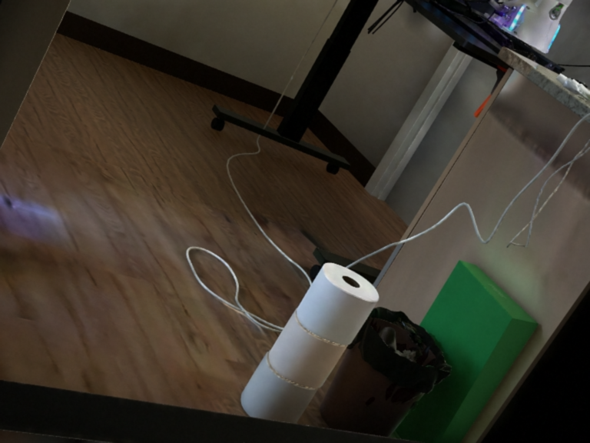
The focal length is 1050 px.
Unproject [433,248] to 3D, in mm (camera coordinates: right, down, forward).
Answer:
(340, 67, 2586)

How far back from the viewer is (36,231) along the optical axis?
2405mm

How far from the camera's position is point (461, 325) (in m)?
2.35

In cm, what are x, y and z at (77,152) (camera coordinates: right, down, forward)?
(-61.0, -19.3, 295.1)

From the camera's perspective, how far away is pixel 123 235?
2626 millimetres

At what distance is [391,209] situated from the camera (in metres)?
4.12

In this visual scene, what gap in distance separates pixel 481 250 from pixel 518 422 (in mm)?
402

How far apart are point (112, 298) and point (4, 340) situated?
1.276ft

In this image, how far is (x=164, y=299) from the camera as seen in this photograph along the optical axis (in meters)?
2.44

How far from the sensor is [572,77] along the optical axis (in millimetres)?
3574

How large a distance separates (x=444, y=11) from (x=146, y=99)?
1189mm

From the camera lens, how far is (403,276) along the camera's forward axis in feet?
8.68

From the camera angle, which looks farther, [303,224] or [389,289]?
[303,224]

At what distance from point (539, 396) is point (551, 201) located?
0.44m

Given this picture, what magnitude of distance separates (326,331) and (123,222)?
80.6cm

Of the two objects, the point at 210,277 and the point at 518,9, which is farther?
the point at 518,9

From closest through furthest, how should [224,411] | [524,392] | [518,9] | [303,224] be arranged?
[224,411], [524,392], [518,9], [303,224]

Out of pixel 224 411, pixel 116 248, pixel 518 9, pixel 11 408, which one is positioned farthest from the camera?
pixel 518 9

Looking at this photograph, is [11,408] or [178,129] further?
[178,129]

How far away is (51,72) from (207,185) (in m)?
0.67

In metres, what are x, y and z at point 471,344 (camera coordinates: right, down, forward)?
(0.387, 0.270, 2.310)

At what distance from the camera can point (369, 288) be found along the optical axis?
84.88 inches

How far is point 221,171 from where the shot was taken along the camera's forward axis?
136.28 inches
